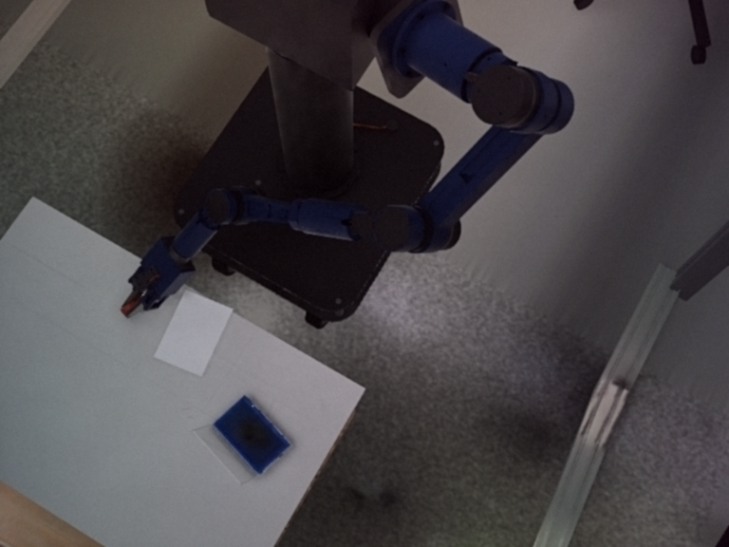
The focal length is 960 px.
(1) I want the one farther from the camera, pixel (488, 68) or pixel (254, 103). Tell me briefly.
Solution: pixel (254, 103)
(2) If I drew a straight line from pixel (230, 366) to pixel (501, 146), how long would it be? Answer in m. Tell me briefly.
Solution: Somewhere around 0.74 m.
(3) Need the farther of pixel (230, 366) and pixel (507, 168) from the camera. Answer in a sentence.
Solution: Pixel (230, 366) is further away.
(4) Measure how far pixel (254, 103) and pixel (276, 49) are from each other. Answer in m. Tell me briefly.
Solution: approx 0.68 m
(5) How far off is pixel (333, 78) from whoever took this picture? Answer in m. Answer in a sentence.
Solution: The depth is 1.60 m.
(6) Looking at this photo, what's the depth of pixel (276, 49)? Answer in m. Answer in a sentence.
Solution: The depth is 1.62 m.
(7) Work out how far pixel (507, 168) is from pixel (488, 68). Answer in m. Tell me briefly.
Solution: About 0.21 m, straight-line.
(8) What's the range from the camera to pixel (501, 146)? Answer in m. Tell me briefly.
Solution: 1.46 m from the camera.
